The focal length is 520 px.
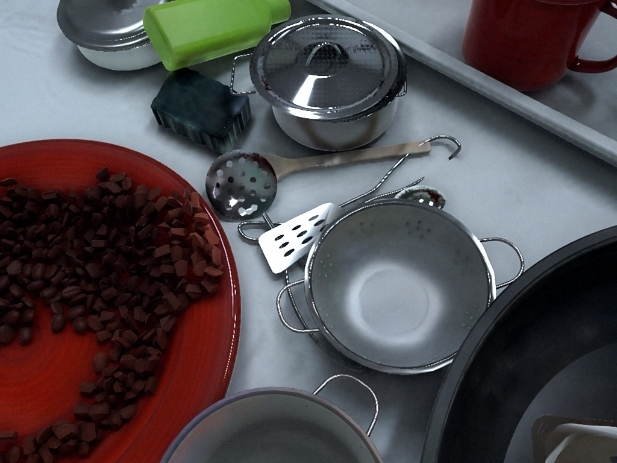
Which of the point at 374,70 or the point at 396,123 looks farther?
the point at 396,123

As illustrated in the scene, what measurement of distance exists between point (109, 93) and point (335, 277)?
232mm

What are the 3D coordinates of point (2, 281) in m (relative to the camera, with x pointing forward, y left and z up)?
(0.307, 0.181, -0.030)

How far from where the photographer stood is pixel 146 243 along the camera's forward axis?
0.309m

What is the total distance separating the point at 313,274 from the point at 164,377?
3.78 inches

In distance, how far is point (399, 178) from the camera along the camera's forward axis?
345 millimetres

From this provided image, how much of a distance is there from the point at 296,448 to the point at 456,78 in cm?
27.3

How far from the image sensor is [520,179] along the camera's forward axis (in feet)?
1.118

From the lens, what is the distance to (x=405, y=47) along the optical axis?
0.366 metres

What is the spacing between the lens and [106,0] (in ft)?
1.279

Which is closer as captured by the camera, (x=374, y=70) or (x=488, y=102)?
(x=374, y=70)

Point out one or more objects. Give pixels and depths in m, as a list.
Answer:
- metal bowl (371, 307): 0.294 m
- small steel slotted spoon (235, 157): 0.337 m

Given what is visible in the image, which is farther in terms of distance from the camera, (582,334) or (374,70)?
(374,70)

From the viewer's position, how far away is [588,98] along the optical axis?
36.4 cm

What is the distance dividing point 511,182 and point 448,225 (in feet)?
0.277

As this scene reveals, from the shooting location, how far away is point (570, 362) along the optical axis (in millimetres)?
279

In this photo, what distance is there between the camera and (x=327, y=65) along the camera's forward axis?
13.29 inches

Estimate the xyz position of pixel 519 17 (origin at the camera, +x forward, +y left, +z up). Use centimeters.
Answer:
(31.9, -13.0, 13.2)
